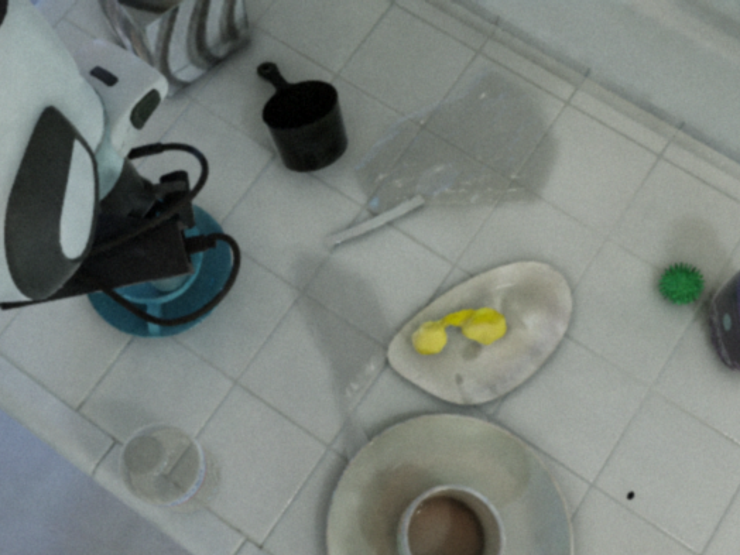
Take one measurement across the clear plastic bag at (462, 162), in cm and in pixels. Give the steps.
Real size: about 20.8 cm
Opposite edges: (376, 217), (539, 114)
Size in pixels = sqrt((539 - 376)^2 + (217 - 114)^2) = 193 px
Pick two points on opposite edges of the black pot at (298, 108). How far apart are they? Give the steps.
Real size: about 8.2 cm
Opposite edges: (264, 123), (340, 104)
Size in pixels = sqrt((340 - 264)^2 + (123 - 104)^2) = 78 px
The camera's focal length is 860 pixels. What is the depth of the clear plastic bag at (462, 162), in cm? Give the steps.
Depth = focal length * real size / size in pixels = 860 * 20.8 / 193 = 92.7 cm
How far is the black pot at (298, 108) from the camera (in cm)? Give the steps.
Depth = focal length * real size / size in pixels = 860 * 8.2 / 78 = 90.4 cm
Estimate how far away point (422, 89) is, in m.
0.931
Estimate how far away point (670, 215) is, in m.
0.884
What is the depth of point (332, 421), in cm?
83.2
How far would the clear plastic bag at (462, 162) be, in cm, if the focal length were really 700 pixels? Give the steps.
Depth = focal length * real size / size in pixels = 700 * 20.8 / 193 = 75.4 cm
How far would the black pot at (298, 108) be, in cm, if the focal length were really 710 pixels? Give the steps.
Depth = focal length * real size / size in pixels = 710 * 8.2 / 78 = 74.6 cm
